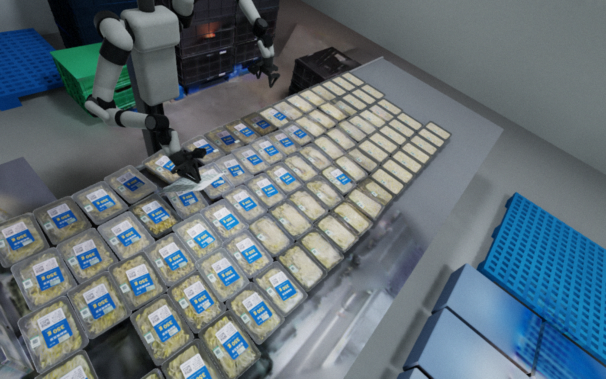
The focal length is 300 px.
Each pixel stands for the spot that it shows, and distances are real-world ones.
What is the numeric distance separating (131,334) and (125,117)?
746 mm

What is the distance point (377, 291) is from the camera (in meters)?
1.222

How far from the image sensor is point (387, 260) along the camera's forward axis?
4.360 ft

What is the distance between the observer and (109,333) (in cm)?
92.8

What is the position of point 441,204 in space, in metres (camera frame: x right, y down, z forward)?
(0.766, 0.080, 1.645)

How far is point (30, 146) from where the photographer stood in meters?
2.227

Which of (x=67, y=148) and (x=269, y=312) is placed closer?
(x=269, y=312)

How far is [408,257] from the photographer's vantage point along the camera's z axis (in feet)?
4.481

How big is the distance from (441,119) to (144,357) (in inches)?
90.05

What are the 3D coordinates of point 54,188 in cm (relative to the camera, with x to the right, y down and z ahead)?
(-172.2, -0.6, 205.5)

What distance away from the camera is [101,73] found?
3.564 ft

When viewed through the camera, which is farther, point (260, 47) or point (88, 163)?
point (88, 163)

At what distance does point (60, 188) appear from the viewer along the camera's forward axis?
6.774 ft

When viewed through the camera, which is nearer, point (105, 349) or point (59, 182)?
point (105, 349)

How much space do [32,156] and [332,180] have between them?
7.368 feet

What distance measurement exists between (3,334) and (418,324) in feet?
6.788

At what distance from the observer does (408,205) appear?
158.0 centimetres
